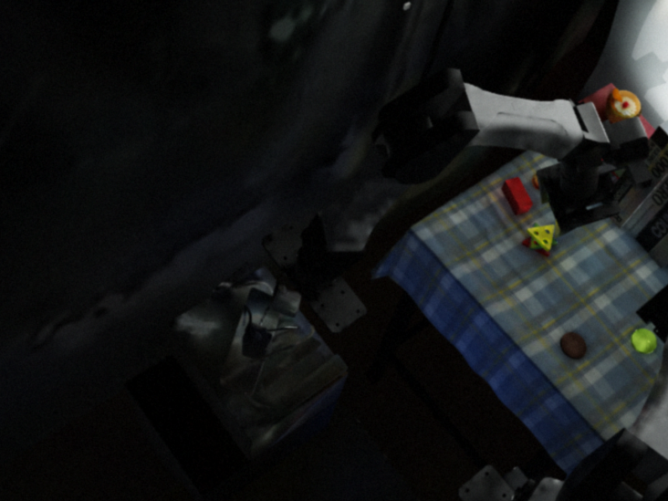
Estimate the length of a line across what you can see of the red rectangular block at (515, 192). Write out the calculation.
Real size ≈ 6.5 cm
Opposite edges: (509, 179), (525, 212)
Size in the image = √((525 - 509)² + (212 - 179)²) = 37 px
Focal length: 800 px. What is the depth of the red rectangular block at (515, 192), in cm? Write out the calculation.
Distance = focal length × real size / size in the image = 800 × 6.5 / 37 = 140.5 cm
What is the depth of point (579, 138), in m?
1.036
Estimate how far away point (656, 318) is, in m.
1.098
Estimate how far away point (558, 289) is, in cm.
137.2
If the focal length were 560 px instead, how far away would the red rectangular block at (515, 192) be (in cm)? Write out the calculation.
Distance = focal length × real size / size in the image = 560 × 6.5 / 37 = 98.4 cm
